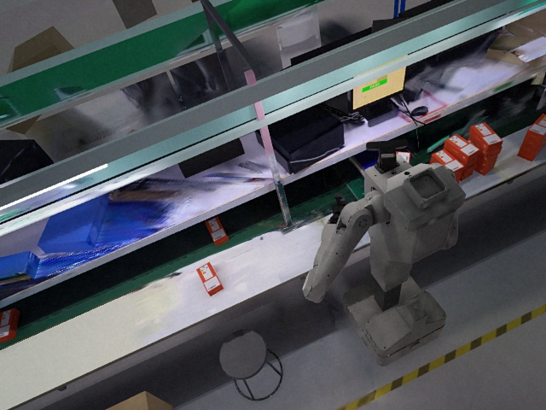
Give the depth of point (416, 172) relative to the camera. (in meters) Tell me briefly. -> Around 1.57 m.
What is the Euclidean distance between point (423, 110) and the cardboard box near (513, 42) in meters? Tell me briefly. -> ~0.82 m
What's the range from the camera to the round dark stool near (235, 361) in meters? Tell me briefly. -> About 2.33 m from the camera.
How much distance lies between point (349, 314) and the orange box near (217, 237), point to point in meters? Tell me briefly. -> Roughly 1.07 m.
What is the direct line distance between the round dark stool near (235, 361) and point (415, 163) in meters? Tell me briefly. -> I get 1.77 m.
I want the depth gap: how far behind point (423, 110) is point (349, 314) in meters? Tell me briefly. -> by 0.39 m
Of point (382, 258) and point (538, 137), which has the smaller depth? Tell me briefly. -> Point (382, 258), it seems.
If I'm looking through this camera, how far away is the cardboard box near (513, 42) in meters? Tell me briefly. -> About 2.49 m from the camera.
